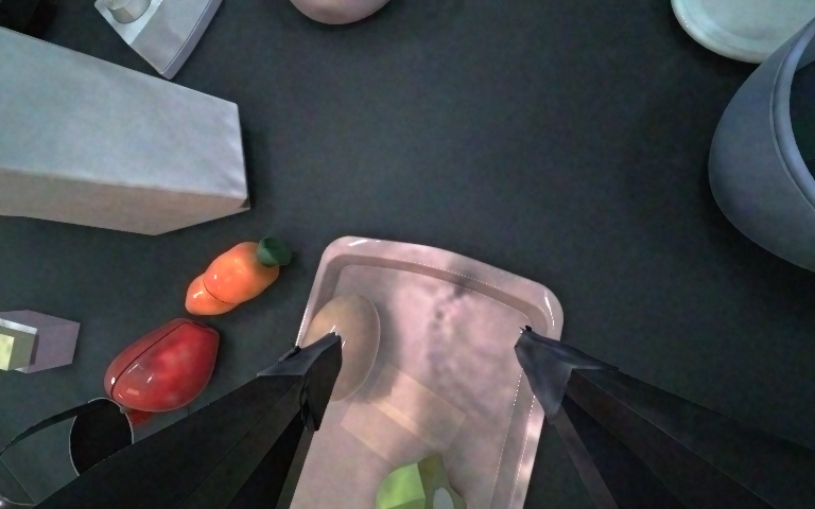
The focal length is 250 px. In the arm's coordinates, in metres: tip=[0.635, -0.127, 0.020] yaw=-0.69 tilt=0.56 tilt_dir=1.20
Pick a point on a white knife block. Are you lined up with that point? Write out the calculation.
White knife block: at (59, 144)
Going straight down, the gripper lands at: (441, 320)
Offset right in the image ≈ -0.173 m
Offset up in the image ≈ 0.090 m
Image right, in the arm's axes = (cos(yaw), sin(yaw)) = (cos(-0.69), sin(-0.69)) = (0.771, -0.637)
Image up, in the arm's axes = (-sin(yaw), cos(yaw)) = (0.637, 0.771)
Move = offset right · image right + offset up · image up = -0.173 · (0.771, -0.637) + 0.090 · (0.637, 0.771) = (-0.076, 0.180) m
New position = tip + move = (0.635, -0.127) + (-0.076, 0.180) = (0.559, 0.053) m
Length of the move = √((-0.076)² + 0.180²) = 0.195 m
Lined up (within 0.02 m)? 0.195 ≥ 0.02, so no
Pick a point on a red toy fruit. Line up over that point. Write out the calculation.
Red toy fruit: at (169, 373)
Going straight down, the gripper lands at: (441, 320)
Offset right in the image ≈ -0.162 m
Offset up in the image ≈ -0.030 m
Image right, in the arm's axes = (cos(yaw), sin(yaw)) = (cos(-0.69), sin(-0.69)) = (0.771, -0.637)
Image up, in the arm's axes = (-sin(yaw), cos(yaw)) = (0.637, 0.771)
Move = offset right · image right + offset up · image up = -0.162 · (0.771, -0.637) + (-0.030) · (0.637, 0.771) = (-0.144, 0.080) m
New position = tip + move = (0.635, -0.127) + (-0.144, 0.080) = (0.491, -0.047) m
Length of the move = √((-0.144)² + 0.080²) = 0.165 m
Lined up to begin with (within 0.02 m)? 0.165 ≥ 0.02, so no
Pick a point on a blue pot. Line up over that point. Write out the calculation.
Blue pot: at (765, 145)
Going straight down, the gripper lands at: (441, 320)
Offset right in the image ≈ 0.124 m
Offset up in the image ≈ 0.076 m
Image right, in the arm's axes = (cos(yaw), sin(yaw)) = (cos(-0.69), sin(-0.69)) = (0.771, -0.637)
Image up, in the arm's axes = (-sin(yaw), cos(yaw)) = (0.637, 0.771)
Move = offset right · image right + offset up · image up = 0.124 · (0.771, -0.637) + 0.076 · (0.637, 0.771) = (0.144, -0.020) m
New position = tip + move = (0.635, -0.127) + (0.144, -0.020) = (0.779, -0.147) m
Length of the move = √(0.144² + (-0.020)²) = 0.145 m
Lined up to begin with (within 0.02 m)? 0.145 ≥ 0.02, so no
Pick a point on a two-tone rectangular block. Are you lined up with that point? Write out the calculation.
Two-tone rectangular block: at (18, 345)
Going straight down, the gripper lands at: (441, 320)
Offset right in the image ≈ -0.312 m
Offset up in the image ≈ -0.023 m
Image right, in the arm's axes = (cos(yaw), sin(yaw)) = (cos(-0.69), sin(-0.69)) = (0.771, -0.637)
Image up, in the arm's axes = (-sin(yaw), cos(yaw)) = (0.637, 0.771)
Move = offset right · image right + offset up · image up = -0.312 · (0.771, -0.637) + (-0.023) · (0.637, 0.771) = (-0.255, 0.181) m
New position = tip + move = (0.635, -0.127) + (-0.255, 0.181) = (0.380, 0.054) m
Length of the move = √((-0.255)² + 0.181²) = 0.313 m
Lined up (within 0.02 m)? 0.313 ≥ 0.02, so no
